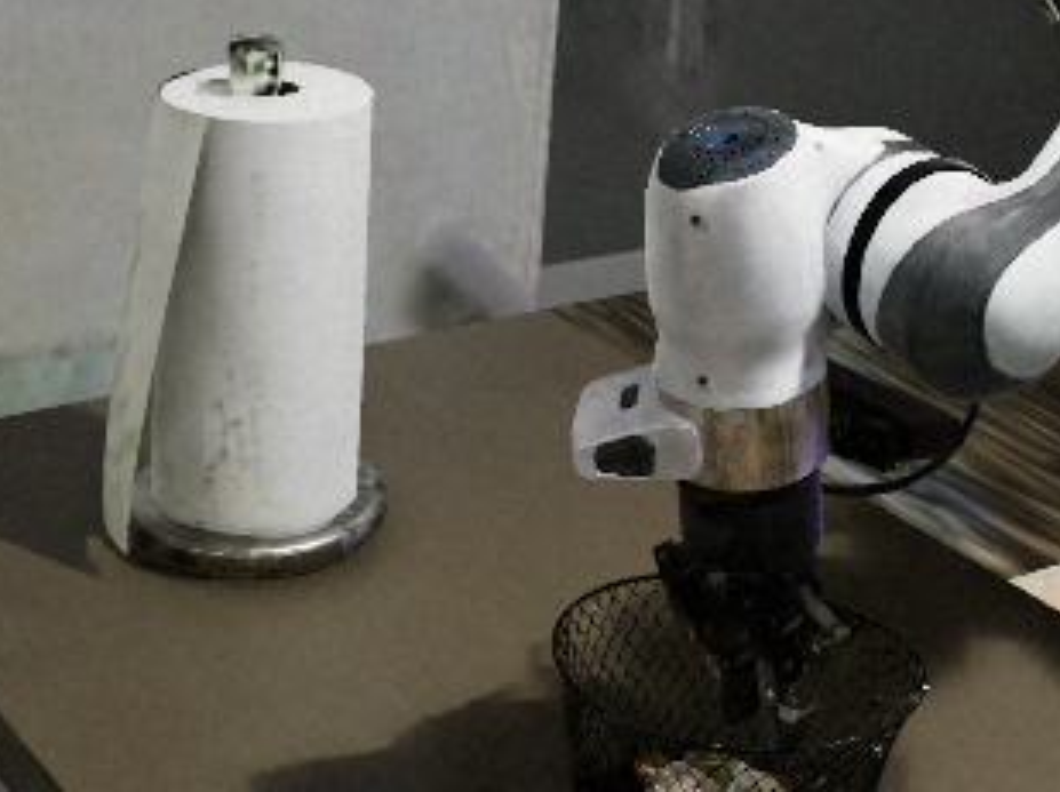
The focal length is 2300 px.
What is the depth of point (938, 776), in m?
1.31
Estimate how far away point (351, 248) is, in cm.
146.8
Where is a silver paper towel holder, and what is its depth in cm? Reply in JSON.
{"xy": [351, 526], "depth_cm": 150.5}
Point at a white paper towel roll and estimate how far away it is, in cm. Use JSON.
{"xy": [293, 166], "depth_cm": 142.0}
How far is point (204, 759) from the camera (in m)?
1.28
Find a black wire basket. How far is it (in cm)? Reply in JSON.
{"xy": [567, 615], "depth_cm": 124.5}
